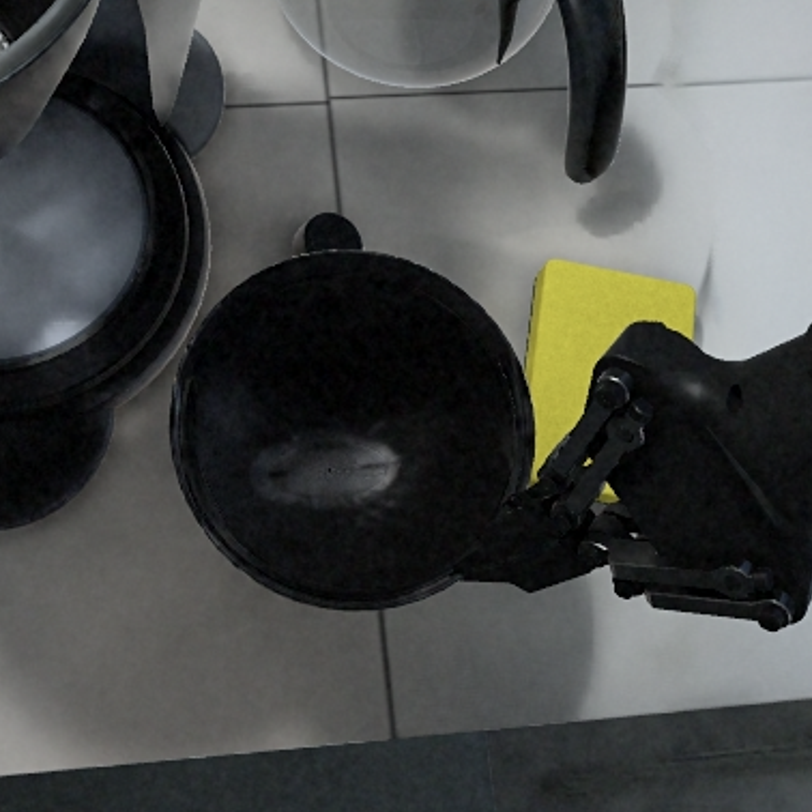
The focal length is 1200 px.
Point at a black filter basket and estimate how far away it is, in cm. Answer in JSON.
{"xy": [407, 432], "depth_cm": 50.3}
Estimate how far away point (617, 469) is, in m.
0.351
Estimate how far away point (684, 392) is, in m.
0.330
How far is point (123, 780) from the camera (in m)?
1.027
